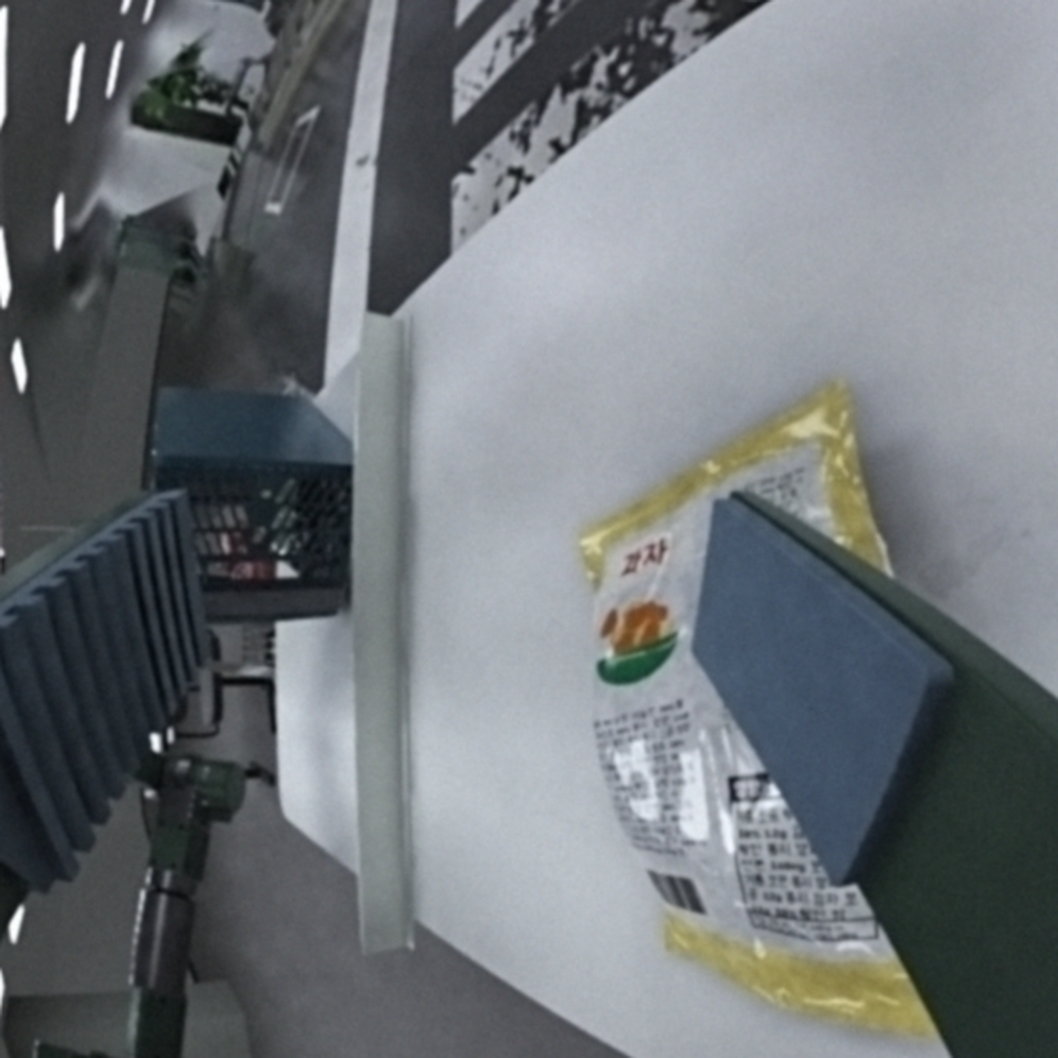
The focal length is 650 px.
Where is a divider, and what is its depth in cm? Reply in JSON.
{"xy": [376, 732], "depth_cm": 54.3}
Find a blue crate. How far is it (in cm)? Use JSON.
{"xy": [254, 437], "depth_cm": 61.8}
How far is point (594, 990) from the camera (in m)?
0.336
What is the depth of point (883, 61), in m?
0.180
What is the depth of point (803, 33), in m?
0.211
